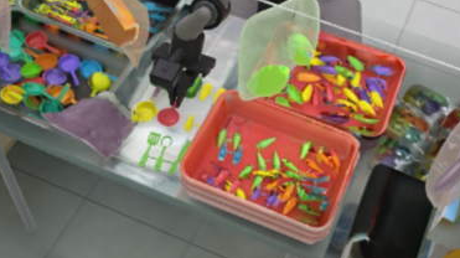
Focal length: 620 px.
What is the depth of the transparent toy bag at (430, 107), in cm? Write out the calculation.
Real size ≈ 13.9 cm
Opposite edges: (405, 91), (444, 117)
Apparent size = √((444 - 405)² + (117 - 91)²) = 47 px
Depth = focal length × real size / apparent size = 620 × 13.9 / 47 = 183.4 cm
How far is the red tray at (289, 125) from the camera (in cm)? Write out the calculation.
Real size ≈ 26.5 cm
Opposite edges: (194, 135), (343, 194)
Apparent size = √((343 - 194)² + (194 - 135)²) = 160 px
Depth = focal length × real size / apparent size = 620 × 26.5 / 160 = 102.7 cm
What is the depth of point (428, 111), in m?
1.835
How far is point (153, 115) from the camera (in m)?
1.137
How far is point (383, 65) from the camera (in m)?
1.192
